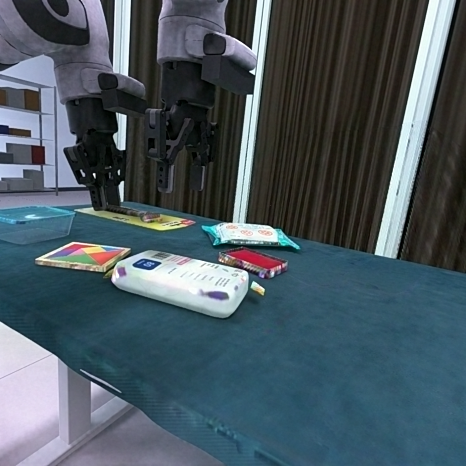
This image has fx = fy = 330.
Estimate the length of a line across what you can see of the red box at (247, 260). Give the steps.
Real size: about 13.0 cm
Edge pixels: (220, 252), (283, 272)
Size in pixels = sqrt((283 - 220)^2 + (272 - 252)^2) = 66 px
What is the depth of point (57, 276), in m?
0.502
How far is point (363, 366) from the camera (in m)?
0.352
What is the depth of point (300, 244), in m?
0.864
